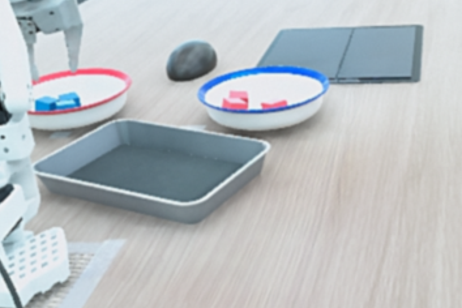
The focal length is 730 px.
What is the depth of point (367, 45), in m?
1.003
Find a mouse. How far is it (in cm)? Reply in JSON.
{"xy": [185, 64], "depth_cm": 93.5}
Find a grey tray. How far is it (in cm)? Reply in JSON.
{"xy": [118, 131], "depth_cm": 76.2}
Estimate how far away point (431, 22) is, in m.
1.096
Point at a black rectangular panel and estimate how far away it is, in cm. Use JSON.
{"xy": [369, 48], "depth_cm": 98.6}
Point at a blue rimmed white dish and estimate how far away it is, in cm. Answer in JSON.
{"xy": [259, 82], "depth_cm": 84.8}
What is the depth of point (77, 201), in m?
0.662
